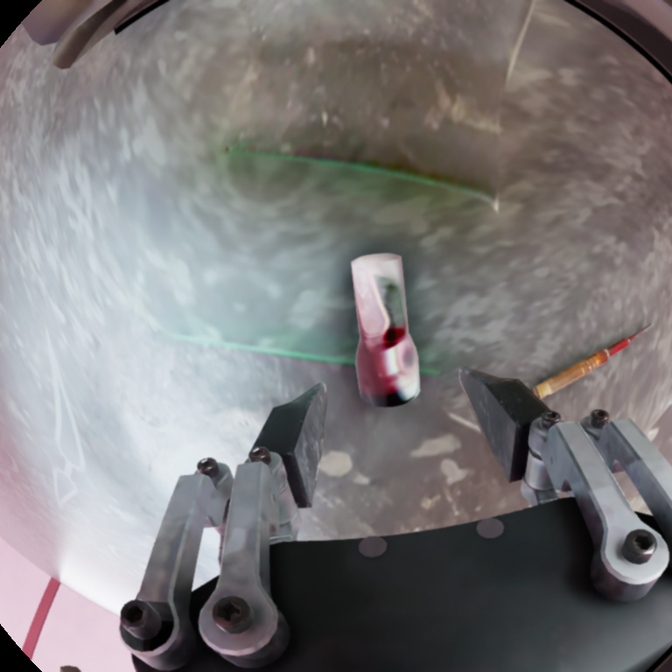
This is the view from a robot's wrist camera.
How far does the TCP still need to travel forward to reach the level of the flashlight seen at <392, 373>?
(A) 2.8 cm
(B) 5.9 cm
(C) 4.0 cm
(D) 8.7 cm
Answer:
(A) 2.8 cm
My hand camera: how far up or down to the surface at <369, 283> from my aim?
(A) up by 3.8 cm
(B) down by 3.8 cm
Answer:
(A) up by 3.8 cm
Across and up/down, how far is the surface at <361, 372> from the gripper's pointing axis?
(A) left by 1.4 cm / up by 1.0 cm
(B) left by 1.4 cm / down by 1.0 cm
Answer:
(B) left by 1.4 cm / down by 1.0 cm
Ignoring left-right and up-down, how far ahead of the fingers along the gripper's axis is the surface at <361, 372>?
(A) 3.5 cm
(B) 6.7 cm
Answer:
(A) 3.5 cm
